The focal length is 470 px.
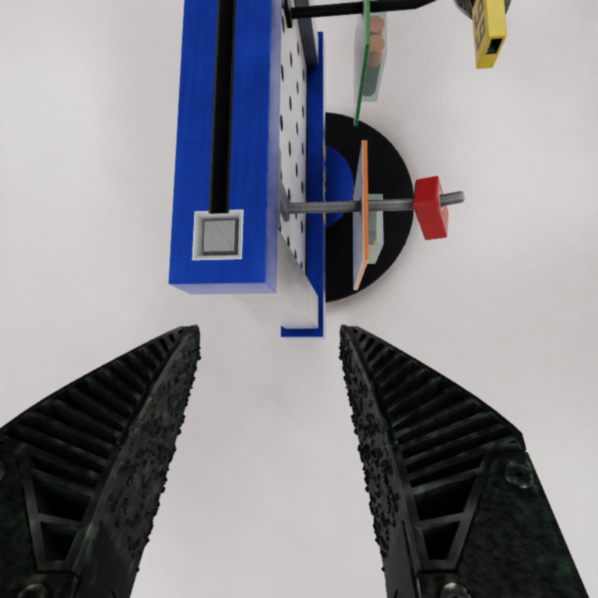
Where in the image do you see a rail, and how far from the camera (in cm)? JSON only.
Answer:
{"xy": [244, 174], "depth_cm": 12.6}

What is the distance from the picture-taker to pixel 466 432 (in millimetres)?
95

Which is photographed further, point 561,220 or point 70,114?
point 70,114

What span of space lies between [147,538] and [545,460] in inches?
11.62

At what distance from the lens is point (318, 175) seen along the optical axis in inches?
11.95

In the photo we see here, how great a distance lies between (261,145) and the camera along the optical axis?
0.13 meters

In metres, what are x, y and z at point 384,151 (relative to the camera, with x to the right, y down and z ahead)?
(0.063, -0.110, 0.352)

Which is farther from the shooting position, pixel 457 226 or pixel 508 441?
pixel 457 226

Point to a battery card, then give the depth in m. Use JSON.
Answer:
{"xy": [367, 41], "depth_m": 0.216}

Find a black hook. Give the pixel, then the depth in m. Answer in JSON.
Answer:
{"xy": [300, 12], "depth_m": 0.230}

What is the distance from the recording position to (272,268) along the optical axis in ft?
0.43

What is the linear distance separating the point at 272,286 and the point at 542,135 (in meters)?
0.31

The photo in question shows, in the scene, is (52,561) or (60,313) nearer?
(52,561)

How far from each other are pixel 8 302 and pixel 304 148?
0.27 m

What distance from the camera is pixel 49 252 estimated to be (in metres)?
0.39

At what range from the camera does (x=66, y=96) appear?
1.351 ft

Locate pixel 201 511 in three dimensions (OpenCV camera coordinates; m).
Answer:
(-0.070, 0.152, 0.340)

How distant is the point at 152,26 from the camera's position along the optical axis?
411 millimetres

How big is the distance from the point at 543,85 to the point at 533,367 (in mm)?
210

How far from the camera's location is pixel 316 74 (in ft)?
1.03

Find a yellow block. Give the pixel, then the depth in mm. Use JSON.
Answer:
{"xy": [485, 28], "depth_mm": 188}

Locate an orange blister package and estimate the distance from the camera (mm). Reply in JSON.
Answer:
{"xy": [363, 243], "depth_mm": 201}

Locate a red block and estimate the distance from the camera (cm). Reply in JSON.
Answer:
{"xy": [430, 219], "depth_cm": 20.5}
